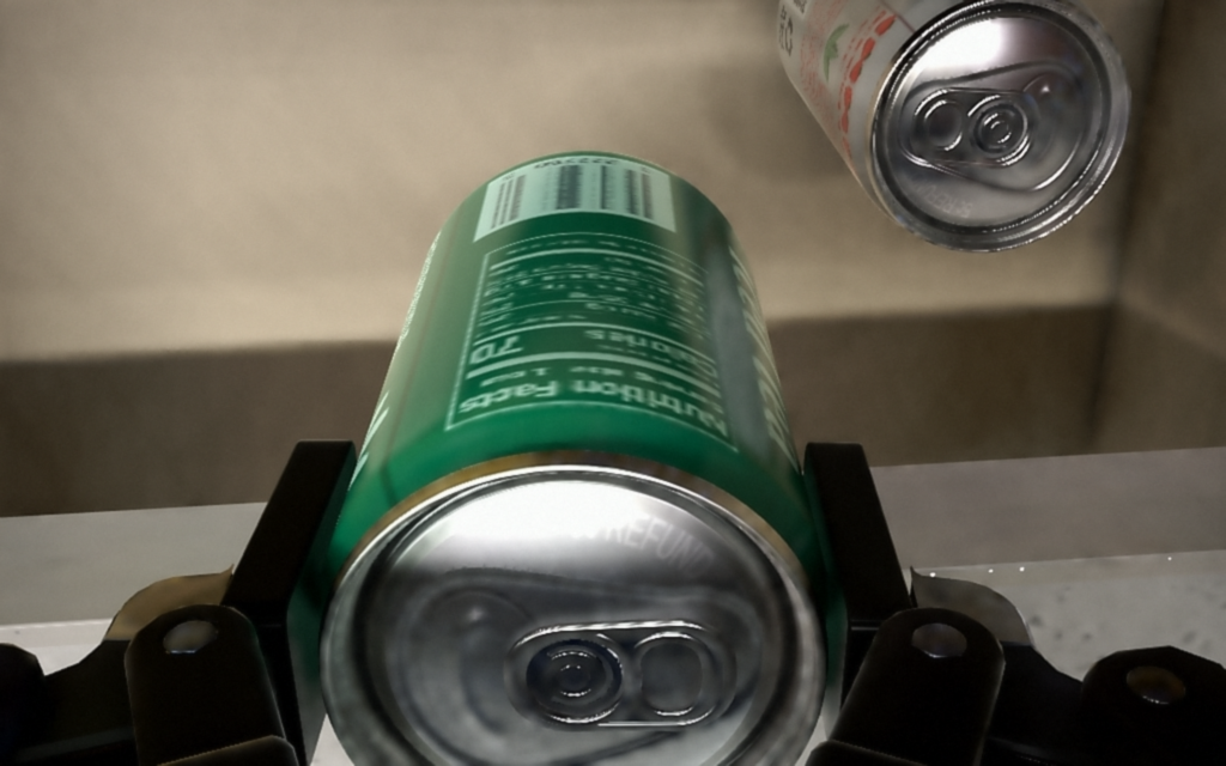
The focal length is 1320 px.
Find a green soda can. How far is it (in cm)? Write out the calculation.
Position in the image: (637, 518)
Opposite edges: (359, 457), (798, 457)
Span in the image = 798 − 359 = 439 px
True span ≈ 4.9 cm
Depth = focal length × true span / span in the image = 1320 × 4.9 / 439 = 14.7 cm
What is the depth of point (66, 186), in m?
0.367
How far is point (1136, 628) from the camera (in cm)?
25.4
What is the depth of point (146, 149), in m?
0.363
